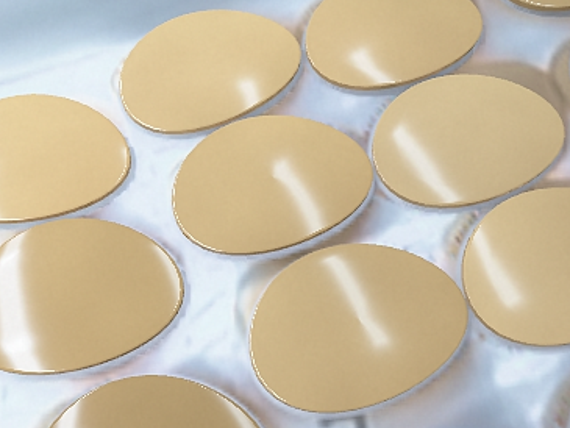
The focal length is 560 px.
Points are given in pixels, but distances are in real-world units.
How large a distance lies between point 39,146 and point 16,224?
2.0 centimetres

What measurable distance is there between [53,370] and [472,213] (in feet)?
0.340

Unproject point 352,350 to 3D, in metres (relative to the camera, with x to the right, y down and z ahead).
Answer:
(0.014, 0.029, 0.118)

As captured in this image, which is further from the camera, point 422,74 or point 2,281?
point 422,74

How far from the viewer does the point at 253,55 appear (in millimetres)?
156

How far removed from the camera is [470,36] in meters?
0.164

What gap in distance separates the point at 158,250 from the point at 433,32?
95 mm

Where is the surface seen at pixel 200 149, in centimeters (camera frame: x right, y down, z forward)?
(-2.1, -1.5, 14.2)

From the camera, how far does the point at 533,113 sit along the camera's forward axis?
0.153 meters

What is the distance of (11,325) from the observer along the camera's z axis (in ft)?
0.383

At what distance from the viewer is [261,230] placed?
0.132 m

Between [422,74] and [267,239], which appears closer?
[267,239]

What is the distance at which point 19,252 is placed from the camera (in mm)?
126

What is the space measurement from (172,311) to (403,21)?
0.101 meters

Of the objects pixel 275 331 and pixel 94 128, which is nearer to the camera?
pixel 275 331

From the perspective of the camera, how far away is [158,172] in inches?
5.60

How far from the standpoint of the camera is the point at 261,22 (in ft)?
0.535
